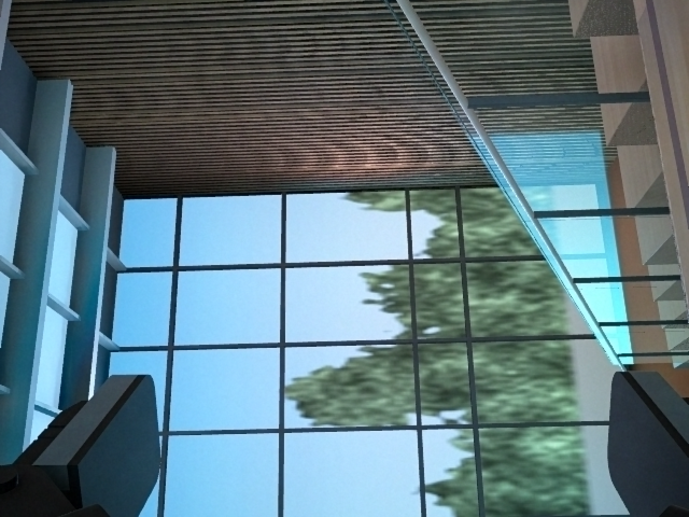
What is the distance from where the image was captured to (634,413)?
130 mm

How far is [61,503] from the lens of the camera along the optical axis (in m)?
0.10

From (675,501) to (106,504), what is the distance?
0.280 ft

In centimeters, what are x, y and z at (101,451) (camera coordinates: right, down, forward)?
(-3.7, 3.0, 11.9)

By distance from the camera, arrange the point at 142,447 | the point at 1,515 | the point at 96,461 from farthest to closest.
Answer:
1. the point at 142,447
2. the point at 96,461
3. the point at 1,515

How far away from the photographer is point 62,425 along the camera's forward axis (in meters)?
0.13

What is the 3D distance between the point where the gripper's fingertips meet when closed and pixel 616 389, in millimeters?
44

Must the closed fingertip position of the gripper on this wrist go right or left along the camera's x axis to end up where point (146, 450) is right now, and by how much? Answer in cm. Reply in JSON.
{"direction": "left", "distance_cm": 4.3}

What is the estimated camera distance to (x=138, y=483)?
136mm

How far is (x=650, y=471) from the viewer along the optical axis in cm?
12.2

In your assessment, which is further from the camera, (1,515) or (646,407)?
(646,407)

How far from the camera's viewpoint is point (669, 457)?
0.375 ft

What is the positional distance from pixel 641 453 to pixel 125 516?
0.09 m

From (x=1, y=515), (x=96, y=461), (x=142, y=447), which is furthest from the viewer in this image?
(x=142, y=447)

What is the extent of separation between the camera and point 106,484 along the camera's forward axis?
12.0 cm

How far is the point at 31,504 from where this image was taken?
0.10 m

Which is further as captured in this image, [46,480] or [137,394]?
[137,394]

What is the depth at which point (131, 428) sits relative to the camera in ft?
0.44

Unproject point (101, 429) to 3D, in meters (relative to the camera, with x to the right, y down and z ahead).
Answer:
(-0.038, 0.026, 0.120)

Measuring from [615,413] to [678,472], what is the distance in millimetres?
30

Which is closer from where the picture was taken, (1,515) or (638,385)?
(1,515)

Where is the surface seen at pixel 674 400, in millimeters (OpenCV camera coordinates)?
(53, 23, 125)

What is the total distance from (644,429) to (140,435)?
0.281ft

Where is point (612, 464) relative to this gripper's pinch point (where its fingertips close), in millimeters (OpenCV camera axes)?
(42, 9, -9)

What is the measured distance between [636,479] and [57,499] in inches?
3.57
